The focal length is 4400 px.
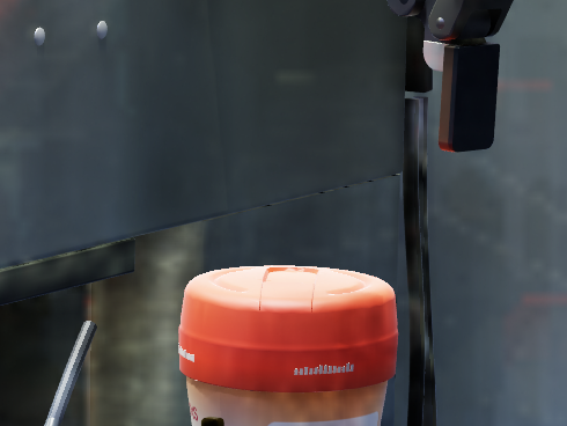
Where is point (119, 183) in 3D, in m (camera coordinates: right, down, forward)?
(-0.064, -0.012, 1.724)

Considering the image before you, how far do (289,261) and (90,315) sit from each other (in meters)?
0.11

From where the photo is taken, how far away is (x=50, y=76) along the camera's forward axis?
167.4cm

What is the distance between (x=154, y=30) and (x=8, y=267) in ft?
0.43

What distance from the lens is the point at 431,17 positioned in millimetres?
1514

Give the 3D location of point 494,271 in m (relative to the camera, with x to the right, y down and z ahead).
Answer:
(0.100, 0.028, 2.085)

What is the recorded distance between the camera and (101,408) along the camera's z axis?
1782mm

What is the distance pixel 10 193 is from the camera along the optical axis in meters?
1.66

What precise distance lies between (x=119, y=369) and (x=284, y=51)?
15.3cm

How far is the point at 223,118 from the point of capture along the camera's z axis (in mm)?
1789

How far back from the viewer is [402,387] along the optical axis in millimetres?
2118

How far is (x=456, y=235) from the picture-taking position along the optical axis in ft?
6.87

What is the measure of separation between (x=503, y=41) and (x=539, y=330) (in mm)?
138

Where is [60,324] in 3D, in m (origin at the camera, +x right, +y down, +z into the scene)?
(-0.090, 0.045, 1.782)

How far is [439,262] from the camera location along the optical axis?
2.10 metres

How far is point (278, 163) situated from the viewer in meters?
1.83

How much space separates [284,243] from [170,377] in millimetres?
89
